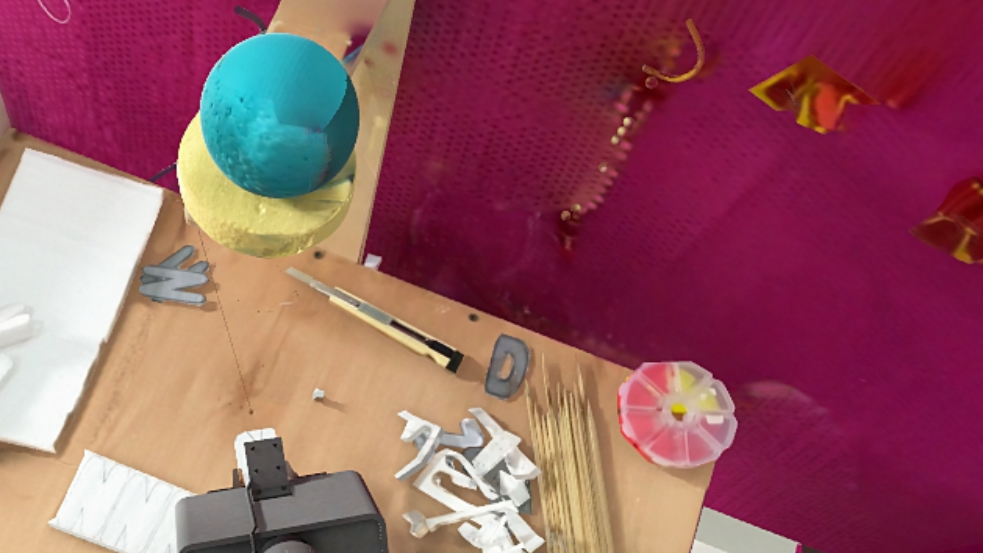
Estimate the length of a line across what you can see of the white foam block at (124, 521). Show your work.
True span ≈ 6.6 cm
Edge pixels: (113, 549), (144, 473)
Span in pixels = √((144 - 113)² + (549 - 473)²) = 82 px
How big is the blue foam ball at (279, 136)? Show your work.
True span ≈ 8.2 cm
Edge pixels: (279, 32), (279, 198)
Span in pixels = 198 - 32 = 166 px
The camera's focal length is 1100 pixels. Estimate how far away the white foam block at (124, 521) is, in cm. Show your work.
Distance = focal length × true span / span in pixels = 1100 × 6.6 / 82 = 88.5 cm
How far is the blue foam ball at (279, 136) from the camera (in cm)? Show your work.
Distance = focal length × true span / span in pixels = 1100 × 8.2 / 166 = 54.3 cm
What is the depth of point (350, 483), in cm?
78.2
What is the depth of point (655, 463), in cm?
94.8
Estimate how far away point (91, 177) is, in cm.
100.3
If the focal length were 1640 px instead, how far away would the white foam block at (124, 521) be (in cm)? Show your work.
Distance = focal length × true span / span in pixels = 1640 × 6.6 / 82 = 132.0 cm
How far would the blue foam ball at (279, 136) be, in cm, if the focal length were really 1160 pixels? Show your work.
Distance = focal length × true span / span in pixels = 1160 × 8.2 / 166 = 57.3 cm
